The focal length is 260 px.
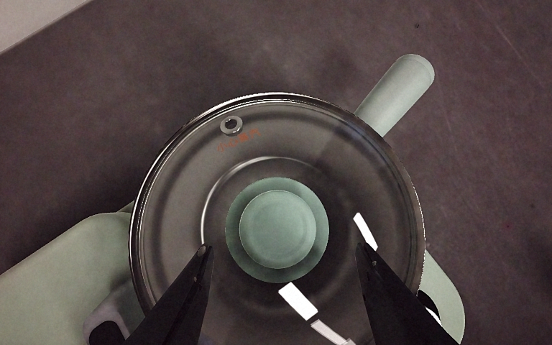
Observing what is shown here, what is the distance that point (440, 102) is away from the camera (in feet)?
1.036

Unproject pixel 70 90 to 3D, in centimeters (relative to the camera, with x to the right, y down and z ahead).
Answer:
(-24.7, -9.9, 31.7)

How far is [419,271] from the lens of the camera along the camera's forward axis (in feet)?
0.449

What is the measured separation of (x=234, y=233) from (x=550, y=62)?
443 mm

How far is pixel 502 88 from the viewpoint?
32.0cm

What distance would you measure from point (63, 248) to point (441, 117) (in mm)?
390

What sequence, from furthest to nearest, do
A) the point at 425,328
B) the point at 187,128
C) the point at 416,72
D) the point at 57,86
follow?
the point at 57,86 > the point at 416,72 > the point at 187,128 > the point at 425,328

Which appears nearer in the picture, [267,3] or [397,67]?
[397,67]

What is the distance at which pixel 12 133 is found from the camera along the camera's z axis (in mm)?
306

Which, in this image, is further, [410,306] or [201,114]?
[201,114]

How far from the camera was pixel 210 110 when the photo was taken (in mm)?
154

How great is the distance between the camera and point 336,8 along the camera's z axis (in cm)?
34.1

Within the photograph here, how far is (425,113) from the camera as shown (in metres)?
0.313

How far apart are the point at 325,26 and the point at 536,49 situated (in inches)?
10.40

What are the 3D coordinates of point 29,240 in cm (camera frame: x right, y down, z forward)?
(-26.3, 7.2, 28.2)

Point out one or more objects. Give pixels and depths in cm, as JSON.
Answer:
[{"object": "small green pot", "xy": [407, 80], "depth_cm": 18.5}]

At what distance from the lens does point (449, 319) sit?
8.54 inches

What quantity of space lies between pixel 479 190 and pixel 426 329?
0.290m
